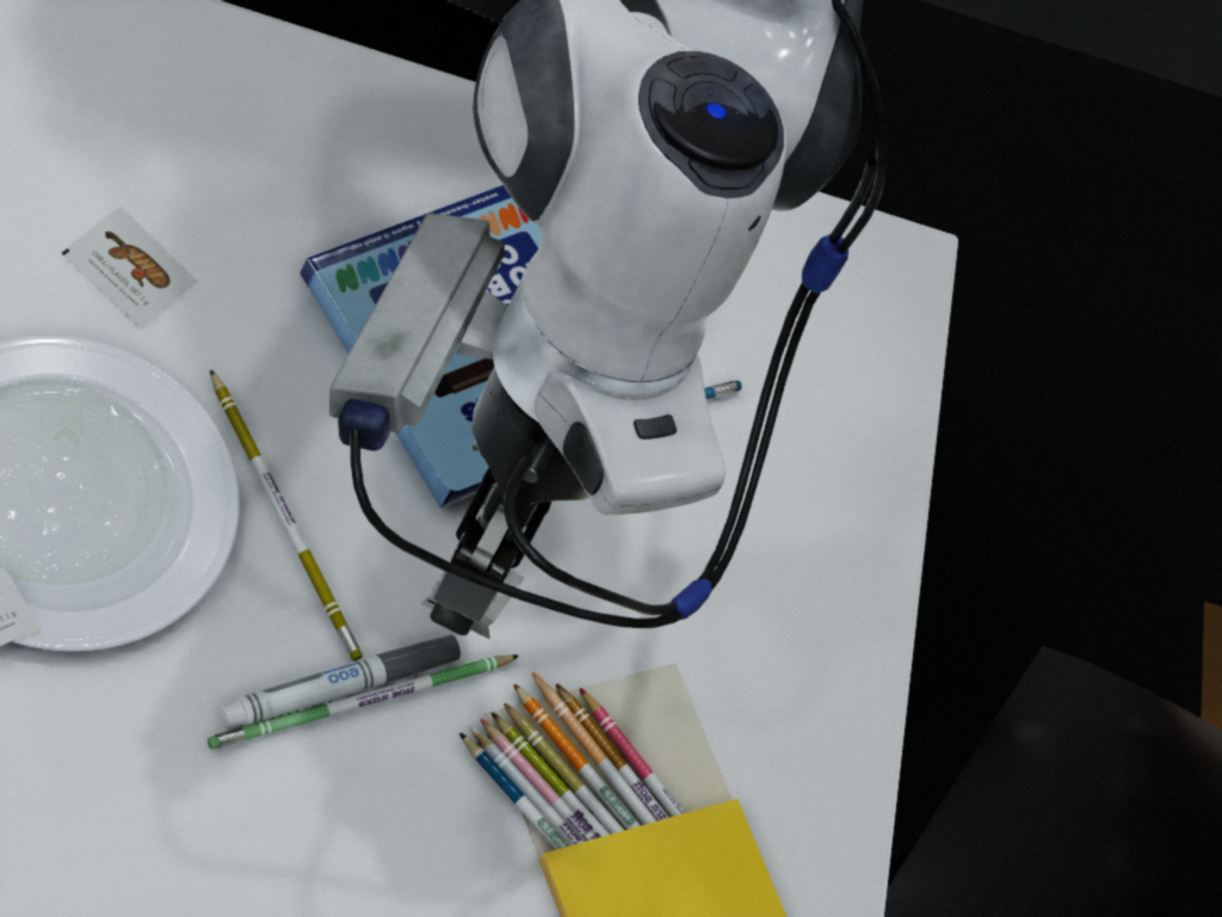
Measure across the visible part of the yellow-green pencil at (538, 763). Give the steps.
Real span ~ 9.0 cm
Opposite edges: (492, 712), (603, 836)
Apparent span = sqrt((603 - 492)**2 + (836 - 712)**2) = 166 px
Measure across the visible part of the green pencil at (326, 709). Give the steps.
Real span ~ 18.2 cm
Opposite edges: (207, 744), (517, 655)
Apparent span = sqrt((517 - 207)**2 + (744 - 655)**2) = 323 px
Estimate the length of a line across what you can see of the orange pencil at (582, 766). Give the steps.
Real span ~ 10.1 cm
Opposite edges: (513, 684), (633, 827)
Apparent span = sqrt((633 - 513)**2 + (827 - 684)**2) = 187 px
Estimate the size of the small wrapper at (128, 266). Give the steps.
Real span ~ 6.3 cm
Opposite edges: (90, 229), (168, 305)
Apparent span = sqrt((168 - 90)**2 + (305 - 229)**2) = 109 px
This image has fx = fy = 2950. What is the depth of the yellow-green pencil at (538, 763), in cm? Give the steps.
Depth = focal length * real span / apparent span = 2950 * 9.0 / 166 = 159.9 cm
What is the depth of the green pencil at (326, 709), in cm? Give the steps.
Depth = focal length * real span / apparent span = 2950 * 18.2 / 323 = 166.2 cm
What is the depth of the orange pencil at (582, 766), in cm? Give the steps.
Depth = focal length * real span / apparent span = 2950 * 10.1 / 187 = 159.3 cm
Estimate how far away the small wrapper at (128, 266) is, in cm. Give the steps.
Depth = focal length * real span / apparent span = 2950 * 6.3 / 109 = 170.5 cm
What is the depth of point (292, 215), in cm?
171.2
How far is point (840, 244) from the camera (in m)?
1.466
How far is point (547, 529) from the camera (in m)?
1.666
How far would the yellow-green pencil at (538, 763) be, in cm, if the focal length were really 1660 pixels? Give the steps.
Depth = focal length * real span / apparent span = 1660 * 9.0 / 166 = 90.0 cm
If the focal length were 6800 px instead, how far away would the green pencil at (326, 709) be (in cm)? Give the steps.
Depth = focal length * real span / apparent span = 6800 * 18.2 / 323 = 383.2 cm
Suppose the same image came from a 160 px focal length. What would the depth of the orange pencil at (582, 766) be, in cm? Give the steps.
Depth = focal length * real span / apparent span = 160 * 10.1 / 187 = 8.6 cm
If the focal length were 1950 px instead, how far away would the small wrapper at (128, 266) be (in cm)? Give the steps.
Depth = focal length * real span / apparent span = 1950 * 6.3 / 109 = 112.7 cm
